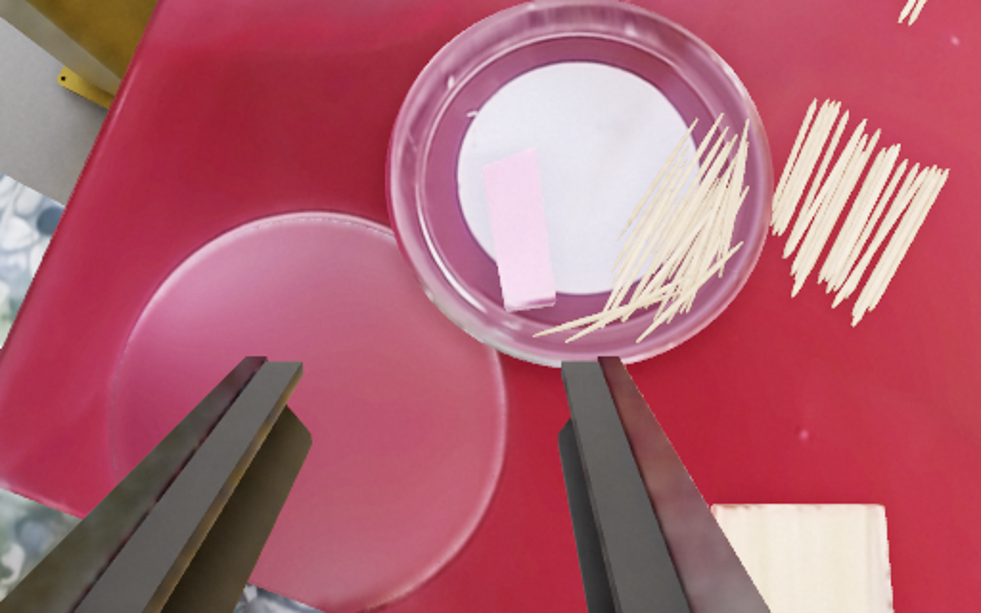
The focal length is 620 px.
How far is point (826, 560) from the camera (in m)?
0.219
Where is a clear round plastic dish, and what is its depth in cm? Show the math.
Position in the image: (552, 69)
Edge pixels: (385, 183), (773, 183)
Size in the image = 773 − 385 = 388 px
True size ≈ 14.9 cm
Distance from the camera = focal length × true size / size in the image = 620 × 14.9 / 388 = 23.8 cm
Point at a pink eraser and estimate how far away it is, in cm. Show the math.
Position in the image: (516, 269)
Edge pixels: (508, 157), (530, 308)
Size in the image = √((530 − 508)² + (308 − 157)²) = 153 px
True size ≈ 5.9 cm
Distance from the camera = focal length × true size / size in the image = 620 × 5.9 / 153 = 23.9 cm
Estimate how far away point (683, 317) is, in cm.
23.4
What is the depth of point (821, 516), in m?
0.221
